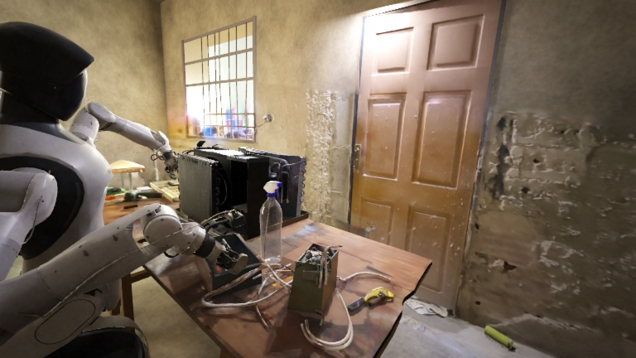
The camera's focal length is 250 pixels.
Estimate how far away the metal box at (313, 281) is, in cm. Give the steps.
Physical span ≈ 19.4 cm
Edge pixels: (305, 311), (324, 246)
Span in pixels = √((324 - 305)² + (311 - 246)²) = 68 px
Depth = focal length · physical span / span in pixels = 250 · 19.4 / 68 = 71.3 cm
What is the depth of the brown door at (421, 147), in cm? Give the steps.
Physical span ≈ 87.6 cm
Edge pixels: (351, 136), (476, 156)
Span in pixels = √((476 - 351)² + (156 - 136)²) = 127 px
Depth = focal length · physical span / span in pixels = 250 · 87.6 / 127 = 172.4 cm
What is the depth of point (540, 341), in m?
1.479
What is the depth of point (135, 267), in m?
0.531
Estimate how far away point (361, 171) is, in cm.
202.7
